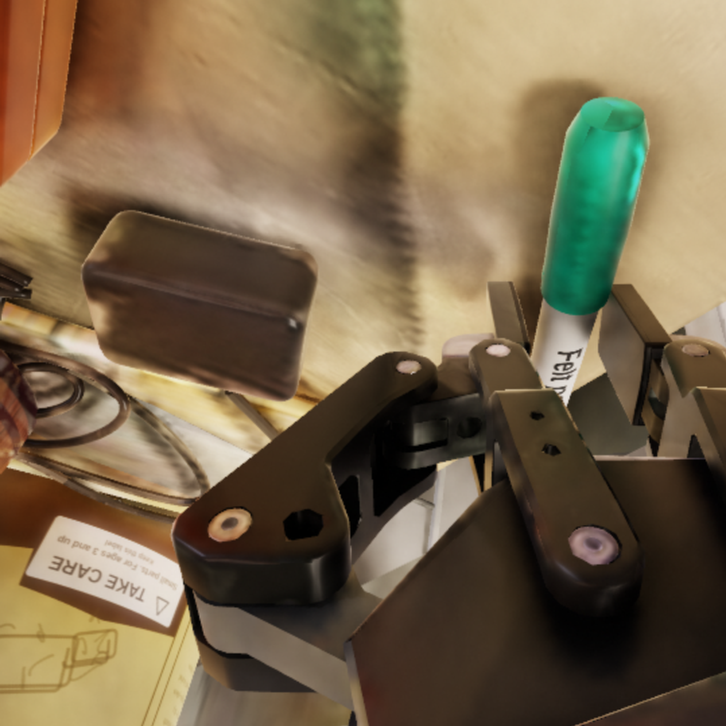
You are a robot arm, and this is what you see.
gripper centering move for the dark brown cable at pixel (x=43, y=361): 164 mm left, 29 mm down
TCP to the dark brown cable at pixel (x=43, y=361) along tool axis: 25 mm
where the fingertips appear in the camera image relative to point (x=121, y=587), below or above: above
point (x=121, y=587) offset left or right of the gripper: 176 mm left
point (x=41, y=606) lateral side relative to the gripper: left
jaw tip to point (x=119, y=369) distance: 149 mm
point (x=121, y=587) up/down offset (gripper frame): 159 mm down
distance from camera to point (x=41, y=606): 262 mm
